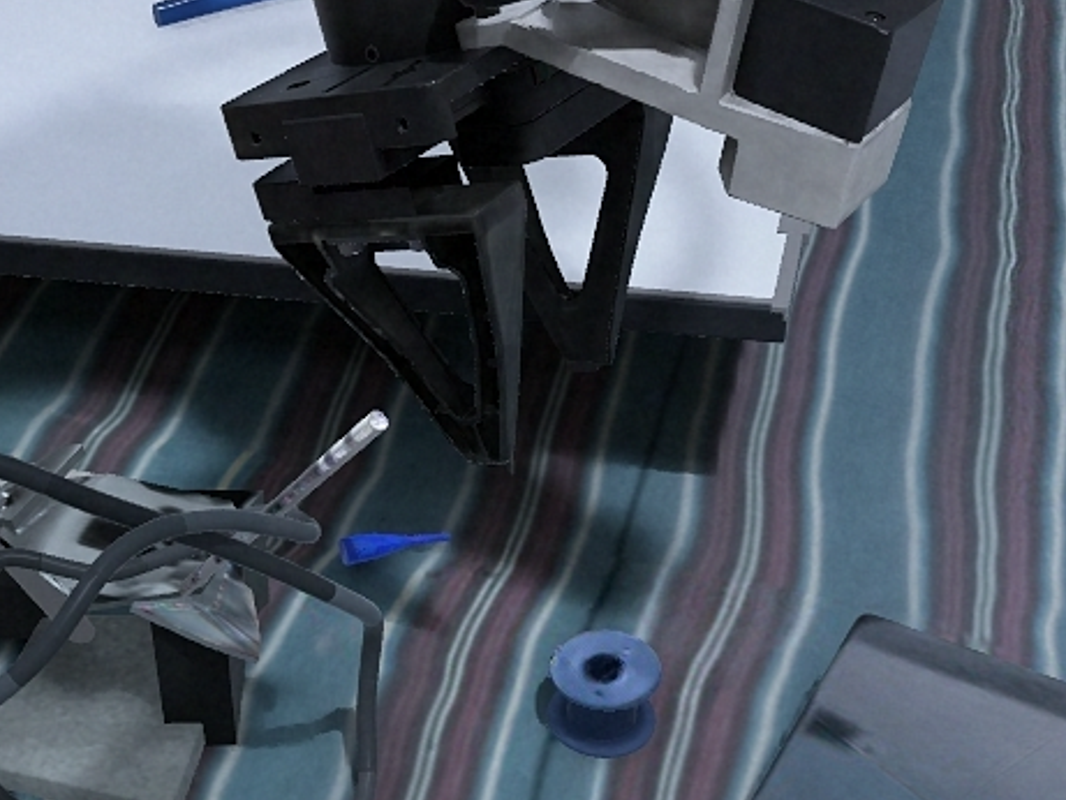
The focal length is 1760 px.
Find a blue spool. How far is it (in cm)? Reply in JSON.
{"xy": [590, 683], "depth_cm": 47.3}
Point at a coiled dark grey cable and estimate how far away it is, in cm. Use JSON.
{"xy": [297, 526], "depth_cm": 40.6}
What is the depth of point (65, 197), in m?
0.58
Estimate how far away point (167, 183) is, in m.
0.58
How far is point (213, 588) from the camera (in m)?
0.46
